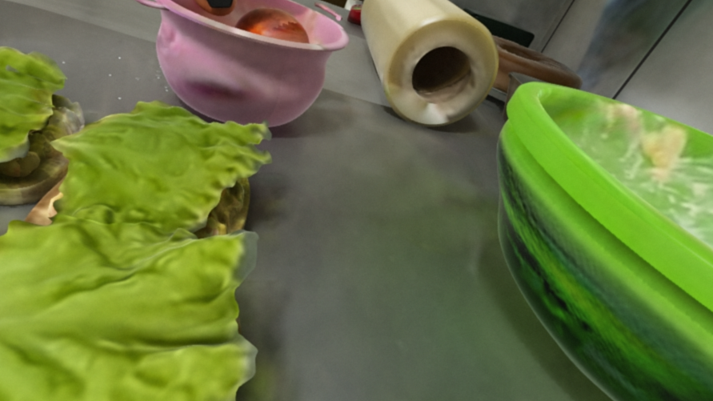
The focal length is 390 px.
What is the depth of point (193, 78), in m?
0.28
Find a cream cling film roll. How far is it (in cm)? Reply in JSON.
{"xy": [440, 75], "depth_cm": 48.5}
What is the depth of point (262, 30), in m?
0.30
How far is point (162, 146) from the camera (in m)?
0.20
